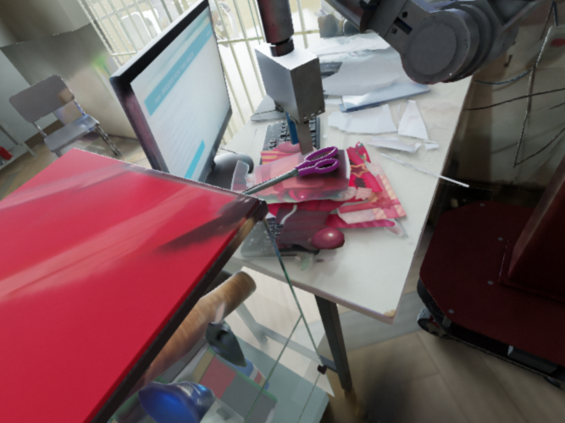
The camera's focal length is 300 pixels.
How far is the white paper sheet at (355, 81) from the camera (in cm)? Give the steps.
Actual span ≈ 19.5 cm
Opposite edges: (327, 94), (391, 66)
Apparent span = √((391 - 327)² + (94 - 66)²) = 70 px
Distance = focal length · actual span / apparent span = 300 · 19.5 / 70 = 83.6 cm
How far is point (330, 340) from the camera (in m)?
0.75
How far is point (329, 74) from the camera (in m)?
0.97
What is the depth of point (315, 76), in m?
0.41
